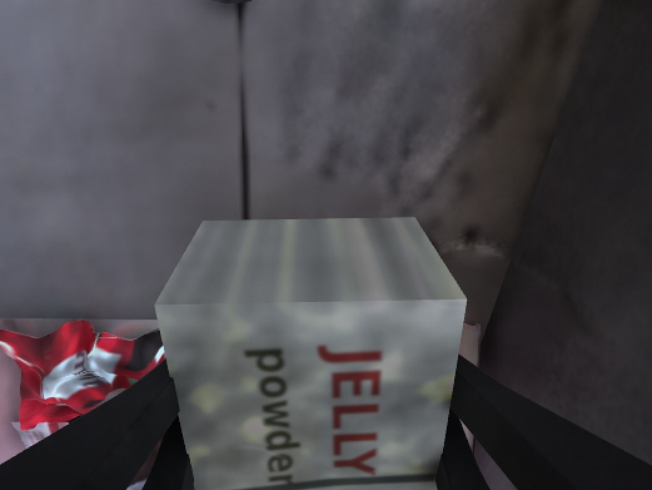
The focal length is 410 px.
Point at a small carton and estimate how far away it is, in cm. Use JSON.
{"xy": [364, 380], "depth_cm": 8.7}
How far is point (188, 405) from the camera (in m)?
0.090
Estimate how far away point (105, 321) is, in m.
0.223
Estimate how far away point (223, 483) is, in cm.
10.3
